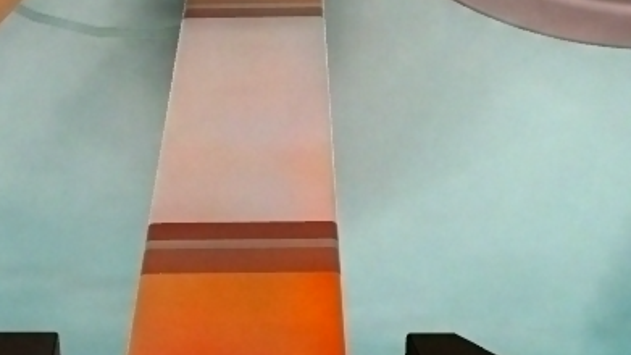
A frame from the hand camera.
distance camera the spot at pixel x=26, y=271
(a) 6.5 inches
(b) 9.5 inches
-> (a)
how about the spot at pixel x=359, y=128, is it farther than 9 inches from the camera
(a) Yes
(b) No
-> (b)
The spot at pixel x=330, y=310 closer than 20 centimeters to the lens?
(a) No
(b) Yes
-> (b)
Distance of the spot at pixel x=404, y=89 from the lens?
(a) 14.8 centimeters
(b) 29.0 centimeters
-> (a)
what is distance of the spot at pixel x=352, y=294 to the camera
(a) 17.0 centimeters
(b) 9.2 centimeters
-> (a)
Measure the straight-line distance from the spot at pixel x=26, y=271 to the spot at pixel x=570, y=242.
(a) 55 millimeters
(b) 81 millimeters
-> (b)
